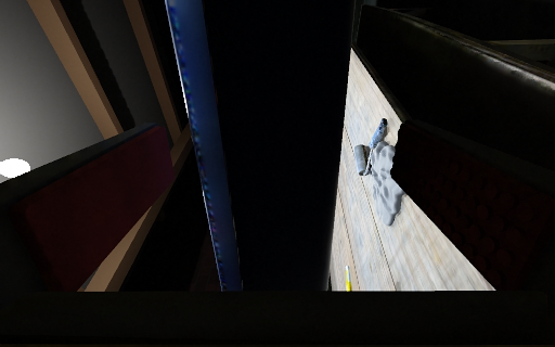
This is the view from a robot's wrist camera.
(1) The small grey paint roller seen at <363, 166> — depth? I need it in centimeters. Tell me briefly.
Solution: 69.9 cm or so.
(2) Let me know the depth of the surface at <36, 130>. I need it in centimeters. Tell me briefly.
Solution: Close to 130.7 cm.
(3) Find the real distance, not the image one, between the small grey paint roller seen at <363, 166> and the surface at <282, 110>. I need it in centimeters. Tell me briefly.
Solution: Close to 66.0 cm.
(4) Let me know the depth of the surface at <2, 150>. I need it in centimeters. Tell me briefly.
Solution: Close to 115.4 cm.
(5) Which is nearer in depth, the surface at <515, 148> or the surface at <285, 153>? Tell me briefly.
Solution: That's the surface at <285, 153>.
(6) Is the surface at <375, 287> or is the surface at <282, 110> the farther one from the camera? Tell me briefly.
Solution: The surface at <375, 287> is the farther one.
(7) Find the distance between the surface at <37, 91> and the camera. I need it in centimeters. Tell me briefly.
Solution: It's 131.1 cm away.
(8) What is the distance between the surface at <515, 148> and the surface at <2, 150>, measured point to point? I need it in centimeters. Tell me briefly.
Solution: Looks like 189.9 cm.
